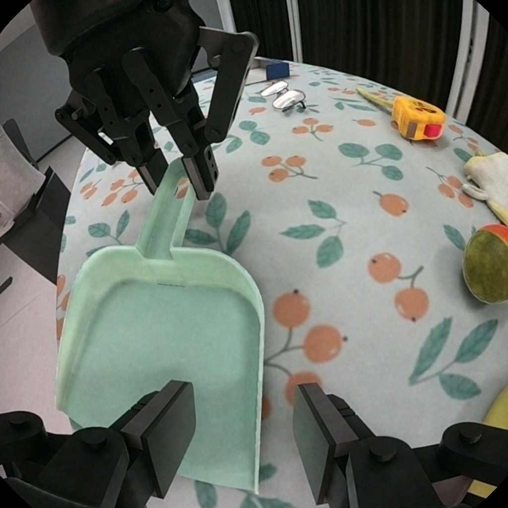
Distance, please: fingertips to the yellow tape measure @ (423,119). (in cm) Use a full sentence.
Answer: The Euclidean distance from the gripper fingertips to the yellow tape measure @ (423,119) is 29.6 cm.
Must the end effector translate rightward to align with the glasses? Answer yes or no.
Answer: Yes.
Could you work out how far sideways the hand must move to line up with the surface at (198,201) (cm)? Use a full sentence.
Answer: Measured sideways from the fingers, the position of the surface at (198,201) is 4.3 cm to the left.
The surface at (392,199) sideways from the fingers: how far (cm)? Use a full sentence.
Answer: To be in line with the surface at (392,199), the fingertips should slide 11.3 cm to the right.
Along the gripper's forward direction, how far do the fingertips have left to the glasses (cm)? Use a full sentence.
Answer: The approach depth from the fingertips to the glasses is about 17.2 cm.
What is the depth gap between the gripper fingertips and the surface at (450,206), along the approach direction only (cm)? Use a full sentence.
Answer: The remaining forward travel before the fingers are even with the surface at (450,206) is 7.0 cm.
